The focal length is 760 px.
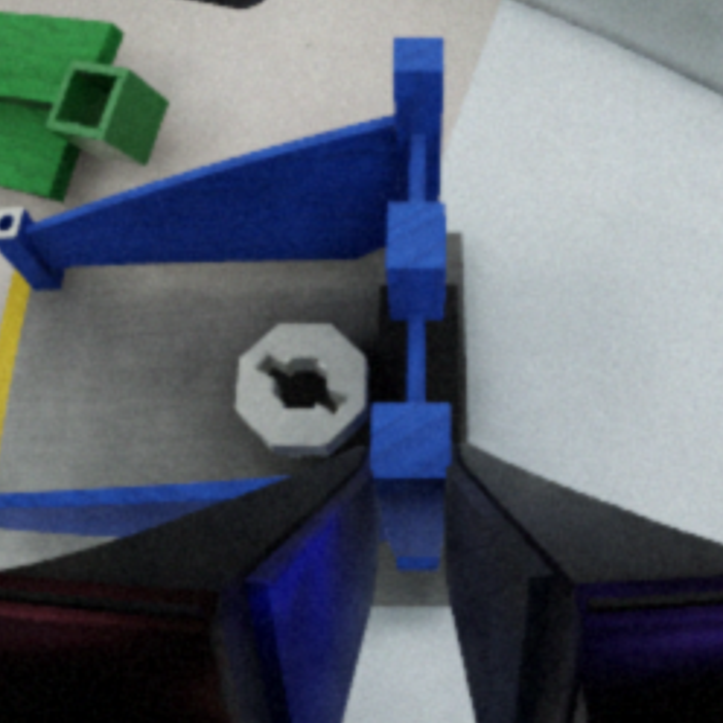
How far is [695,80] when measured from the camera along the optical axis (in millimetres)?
304

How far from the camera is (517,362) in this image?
0.262 m

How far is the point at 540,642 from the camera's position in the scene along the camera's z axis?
0.212ft

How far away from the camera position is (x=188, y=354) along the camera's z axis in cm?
26.1

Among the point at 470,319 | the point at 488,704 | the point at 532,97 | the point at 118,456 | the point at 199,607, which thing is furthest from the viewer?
the point at 532,97

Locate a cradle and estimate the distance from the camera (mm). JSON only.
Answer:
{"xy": [30, 71], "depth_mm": 297}

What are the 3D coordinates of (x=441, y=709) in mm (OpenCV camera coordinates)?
(24, 109, 219)

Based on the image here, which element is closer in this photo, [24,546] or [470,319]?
[24,546]

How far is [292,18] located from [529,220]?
156 mm

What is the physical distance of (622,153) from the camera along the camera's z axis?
294 millimetres

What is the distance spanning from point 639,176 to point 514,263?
0.070m

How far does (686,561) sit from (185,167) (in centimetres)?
28.3

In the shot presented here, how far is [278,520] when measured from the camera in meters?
0.082

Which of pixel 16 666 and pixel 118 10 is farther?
pixel 118 10

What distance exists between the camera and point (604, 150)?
0.295 m

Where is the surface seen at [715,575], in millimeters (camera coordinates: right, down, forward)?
(28, 17, 55)

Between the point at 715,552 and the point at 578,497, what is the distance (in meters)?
0.025

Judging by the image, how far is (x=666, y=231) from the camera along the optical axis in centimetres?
27.8
